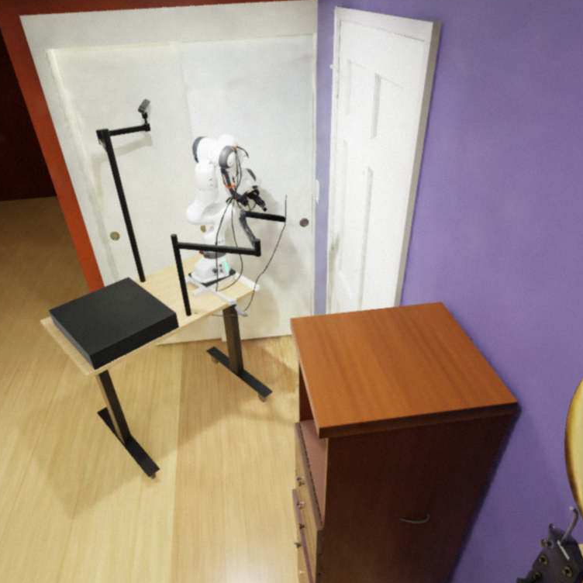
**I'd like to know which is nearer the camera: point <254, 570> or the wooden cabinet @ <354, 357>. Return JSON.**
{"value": "wooden cabinet @ <354, 357>"}

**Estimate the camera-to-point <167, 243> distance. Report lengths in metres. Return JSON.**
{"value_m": 2.99}

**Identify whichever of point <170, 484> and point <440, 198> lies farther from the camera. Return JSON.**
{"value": "point <170, 484>"}

